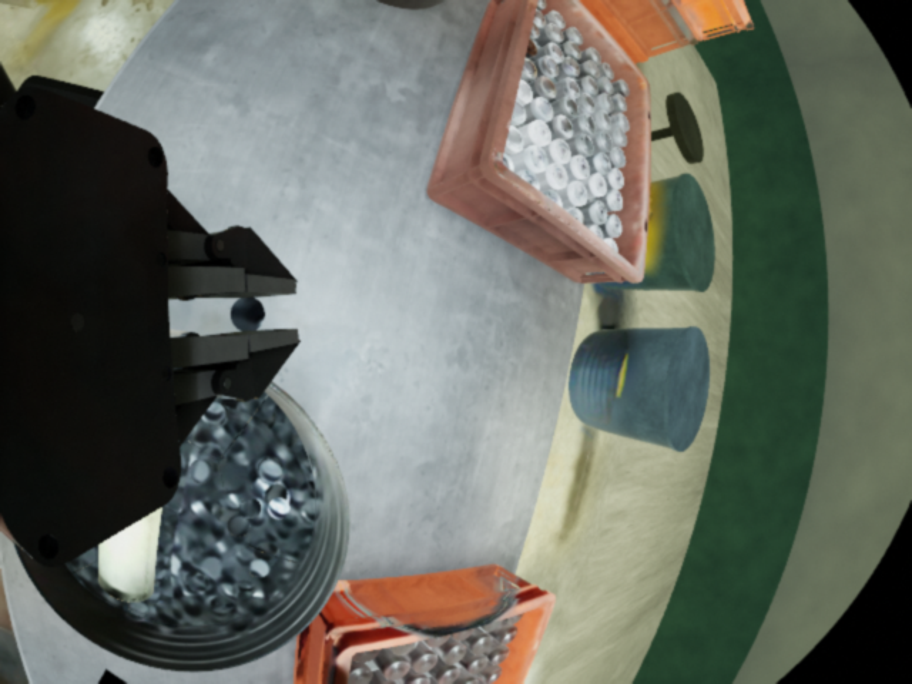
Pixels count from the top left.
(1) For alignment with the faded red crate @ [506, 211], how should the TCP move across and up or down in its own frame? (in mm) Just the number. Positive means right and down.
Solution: +110, -114
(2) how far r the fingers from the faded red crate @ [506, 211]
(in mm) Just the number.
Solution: 350
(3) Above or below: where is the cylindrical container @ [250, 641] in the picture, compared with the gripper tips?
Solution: below
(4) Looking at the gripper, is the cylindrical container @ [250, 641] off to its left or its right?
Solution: left
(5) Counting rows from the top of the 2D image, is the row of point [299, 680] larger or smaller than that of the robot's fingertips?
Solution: larger
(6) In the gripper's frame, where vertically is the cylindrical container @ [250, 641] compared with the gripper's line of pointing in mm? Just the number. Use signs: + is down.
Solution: +219
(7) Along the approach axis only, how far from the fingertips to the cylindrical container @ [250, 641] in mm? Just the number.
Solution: 9
